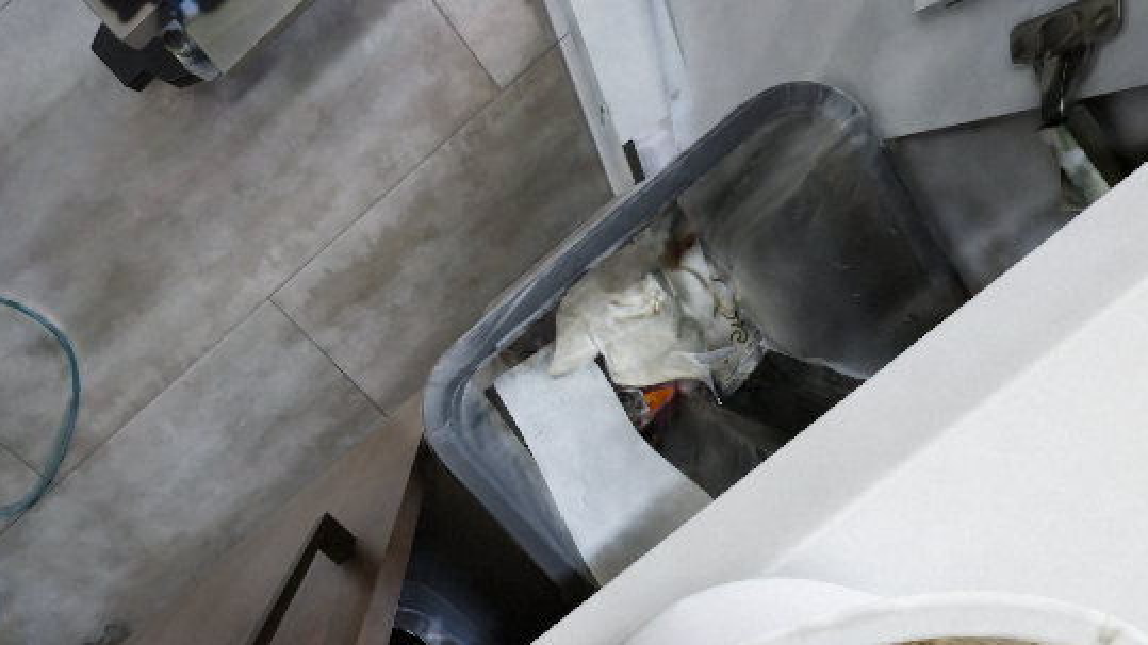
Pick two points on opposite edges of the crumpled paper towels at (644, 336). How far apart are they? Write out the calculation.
Physical size ≈ 12.8 cm
Endpoints: (637, 387), (657, 259)
Size in the image = √((657 − 637)² + (387 − 259)²) = 130 px
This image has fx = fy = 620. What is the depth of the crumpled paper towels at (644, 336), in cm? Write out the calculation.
Distance = focal length × physical size / size in the image = 620 × 12.8 / 130 = 61.0 cm
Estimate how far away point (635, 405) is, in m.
0.66
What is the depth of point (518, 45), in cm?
87.9
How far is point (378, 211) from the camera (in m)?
0.92
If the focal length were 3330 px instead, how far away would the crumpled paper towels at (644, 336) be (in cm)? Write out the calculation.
Distance = focal length × physical size / size in the image = 3330 × 12.8 / 130 = 327.9 cm
